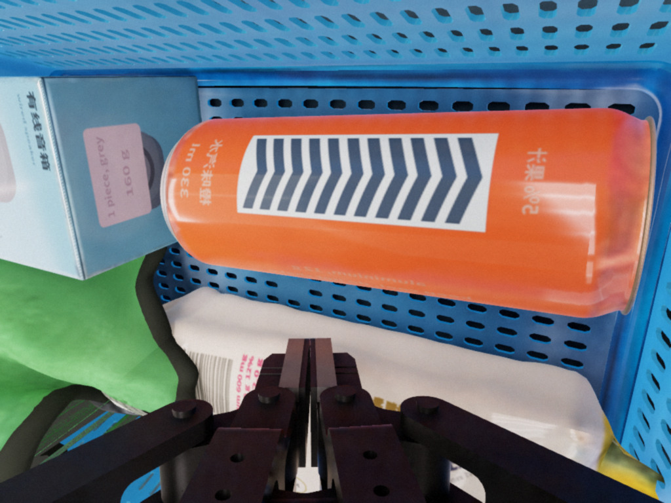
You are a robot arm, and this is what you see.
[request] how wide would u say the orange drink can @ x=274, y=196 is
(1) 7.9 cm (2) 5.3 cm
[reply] (2) 5.3 cm
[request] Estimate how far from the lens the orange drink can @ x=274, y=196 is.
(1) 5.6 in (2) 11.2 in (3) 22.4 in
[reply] (1) 5.6 in
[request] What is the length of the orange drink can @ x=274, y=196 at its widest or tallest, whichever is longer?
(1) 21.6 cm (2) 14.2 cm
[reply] (2) 14.2 cm
